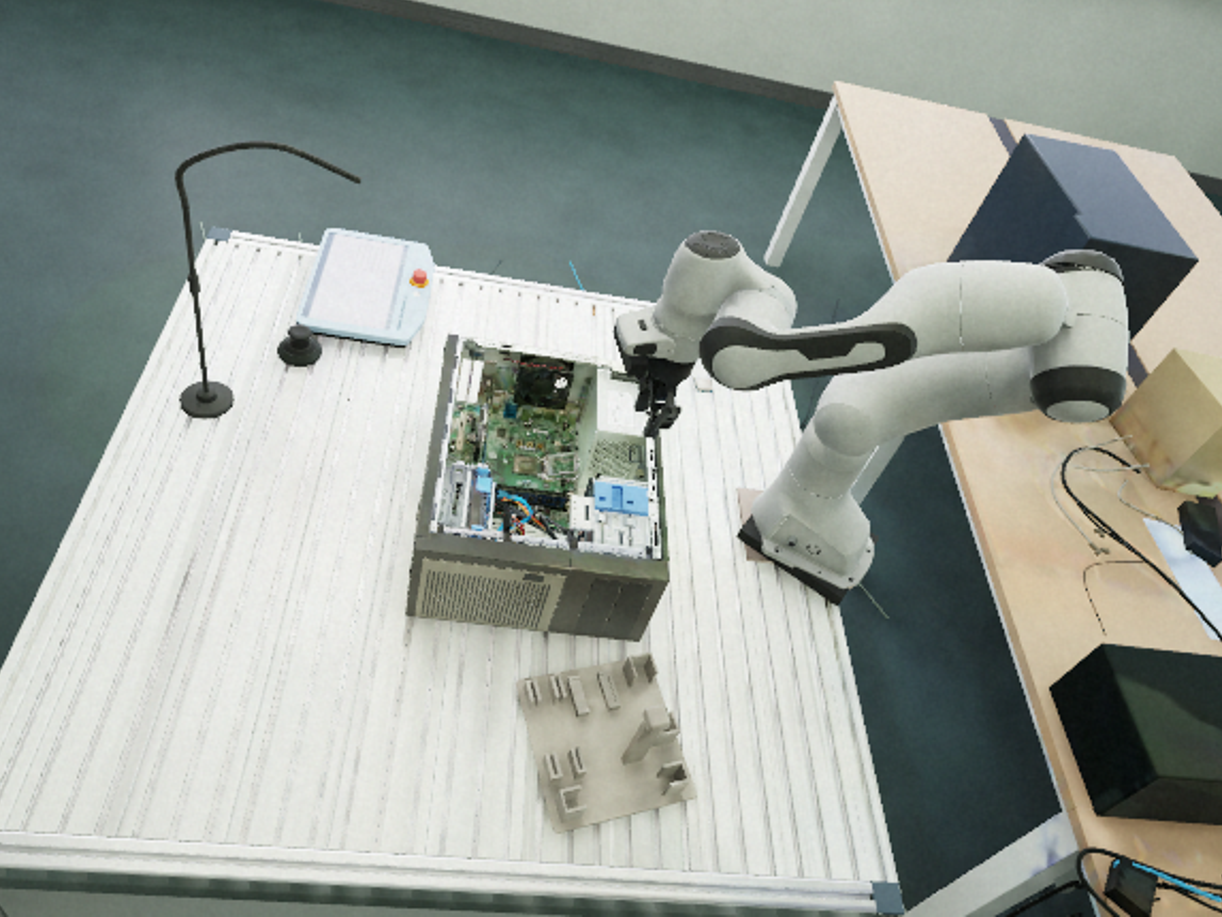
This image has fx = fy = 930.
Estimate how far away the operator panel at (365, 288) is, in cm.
173.7
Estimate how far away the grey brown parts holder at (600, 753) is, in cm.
128.6
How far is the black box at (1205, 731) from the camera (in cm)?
145.3
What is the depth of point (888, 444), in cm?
239.8
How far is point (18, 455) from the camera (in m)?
2.310
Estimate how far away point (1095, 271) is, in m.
1.114
